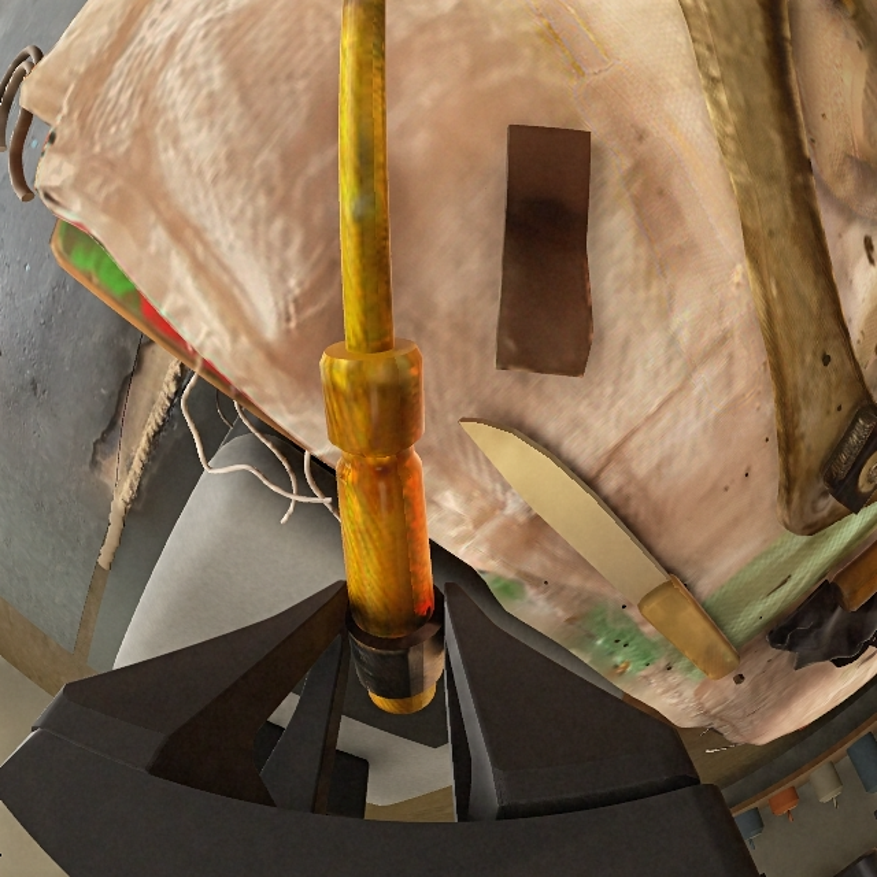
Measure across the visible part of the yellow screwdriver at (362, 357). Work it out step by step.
True span ≈ 1.7 cm
Endpoints: (319, 362), (420, 352)
Apparent span = √((420 − 319)² + (362 − 352)²) = 101 px
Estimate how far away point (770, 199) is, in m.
0.083
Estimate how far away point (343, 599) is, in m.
0.096
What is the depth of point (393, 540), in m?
0.080
